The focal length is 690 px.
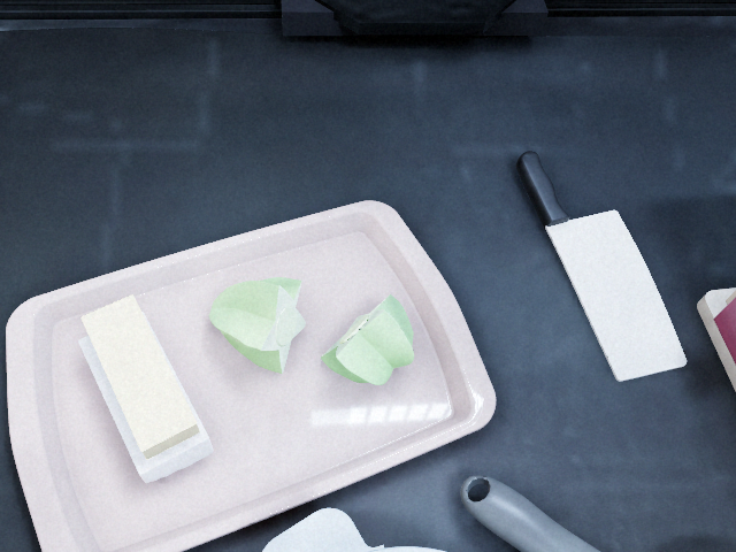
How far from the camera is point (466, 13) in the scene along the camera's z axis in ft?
1.536

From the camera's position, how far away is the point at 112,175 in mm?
418

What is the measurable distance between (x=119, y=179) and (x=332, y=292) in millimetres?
150

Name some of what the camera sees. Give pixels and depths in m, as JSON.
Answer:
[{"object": "green toy", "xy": [375, 344], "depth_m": 0.334}, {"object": "cleaver", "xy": [604, 252], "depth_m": 0.407}, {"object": "star fruit", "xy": [273, 303], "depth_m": 0.331}]

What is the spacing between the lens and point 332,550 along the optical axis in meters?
0.261

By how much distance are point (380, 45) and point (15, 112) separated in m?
0.247

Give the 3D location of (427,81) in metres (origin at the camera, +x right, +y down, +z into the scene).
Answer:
(0.041, -0.136, 0.482)

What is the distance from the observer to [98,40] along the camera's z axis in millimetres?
480

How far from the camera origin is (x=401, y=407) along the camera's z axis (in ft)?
1.145

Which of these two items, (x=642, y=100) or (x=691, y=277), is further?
(x=642, y=100)

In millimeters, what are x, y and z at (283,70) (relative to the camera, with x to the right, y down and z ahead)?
(-58, -141, 477)

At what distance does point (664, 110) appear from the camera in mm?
484

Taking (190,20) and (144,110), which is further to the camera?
(190,20)

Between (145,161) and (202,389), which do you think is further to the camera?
(145,161)

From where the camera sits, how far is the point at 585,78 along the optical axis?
1.626ft

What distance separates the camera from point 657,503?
1.100ft

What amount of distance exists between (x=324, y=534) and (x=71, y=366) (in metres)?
0.165

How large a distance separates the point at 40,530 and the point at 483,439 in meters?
0.206
